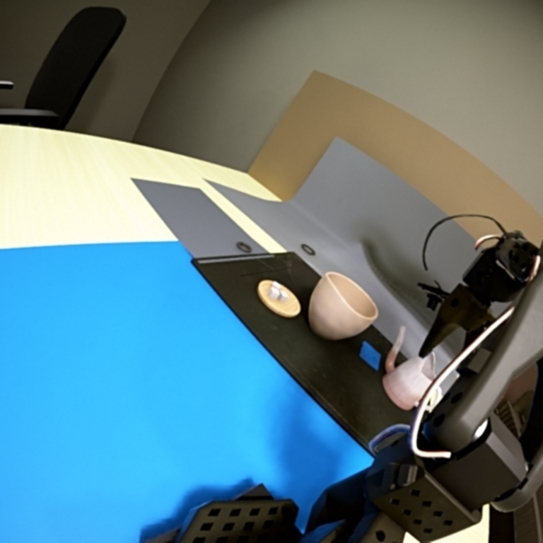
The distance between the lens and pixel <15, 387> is 10 centimeters.
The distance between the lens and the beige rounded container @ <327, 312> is 30 centimeters.
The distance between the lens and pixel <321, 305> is 30 centimeters.
